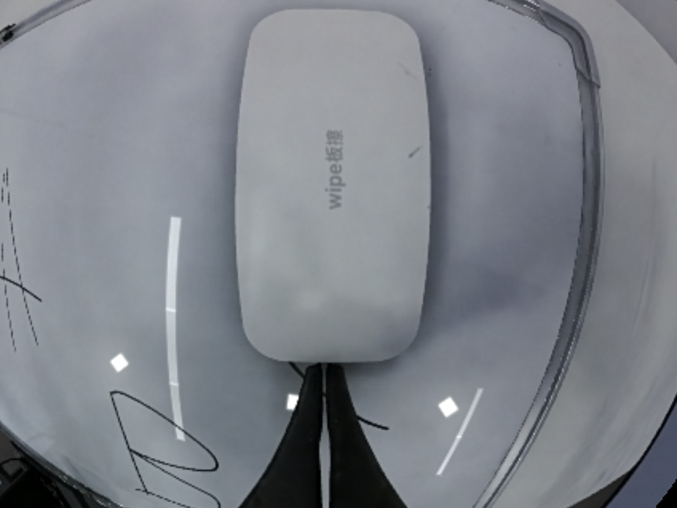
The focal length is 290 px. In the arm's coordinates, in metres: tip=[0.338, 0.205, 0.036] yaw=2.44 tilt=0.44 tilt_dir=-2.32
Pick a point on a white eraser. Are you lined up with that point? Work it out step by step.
White eraser: pixel (313, 122)
Going straight down, the gripper lands at: (326, 362)
Offset right in the picture ~ -0.004 m
Offset up in the picture ~ 0.091 m
Picture right, in the arm's axes = (cos(yaw), sin(yaw)) = (cos(2.44), sin(2.44)) = (-0.764, 0.645)
Picture up, in the arm's axes = (-sin(yaw), cos(yaw)) = (-0.645, -0.764)
Move = offset right * picture right + offset up * picture up = -0.004 * (-0.764, 0.645) + 0.091 * (-0.645, -0.764) = (-0.056, -0.072) m
Target = tip + move = (0.338, 0.205) + (-0.056, -0.072) = (0.282, 0.133) m
Length of the move = sqrt((-0.056)**2 + (-0.072)**2) = 0.091 m
Lined up (within 0.02 m)? 0.091 >= 0.02, so no
